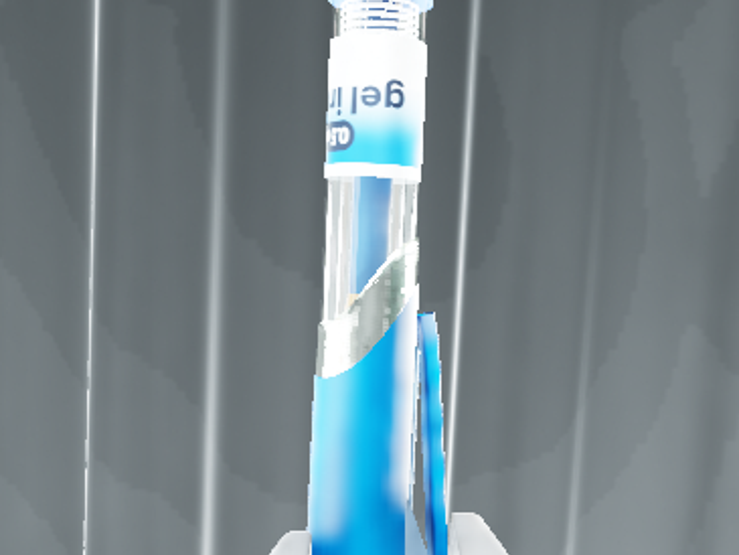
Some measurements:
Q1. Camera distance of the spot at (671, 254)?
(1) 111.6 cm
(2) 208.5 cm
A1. 1

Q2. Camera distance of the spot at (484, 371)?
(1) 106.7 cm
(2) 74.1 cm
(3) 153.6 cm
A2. 1

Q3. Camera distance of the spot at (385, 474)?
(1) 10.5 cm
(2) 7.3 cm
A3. 1

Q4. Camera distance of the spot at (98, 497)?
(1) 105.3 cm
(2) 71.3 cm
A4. 1

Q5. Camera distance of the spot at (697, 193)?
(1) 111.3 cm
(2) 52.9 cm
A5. 1

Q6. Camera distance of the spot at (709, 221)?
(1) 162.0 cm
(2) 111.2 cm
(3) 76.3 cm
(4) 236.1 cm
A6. 2

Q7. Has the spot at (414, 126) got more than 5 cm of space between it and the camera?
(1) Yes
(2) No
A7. 1

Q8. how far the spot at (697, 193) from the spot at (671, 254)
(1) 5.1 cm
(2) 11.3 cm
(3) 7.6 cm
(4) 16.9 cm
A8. 3

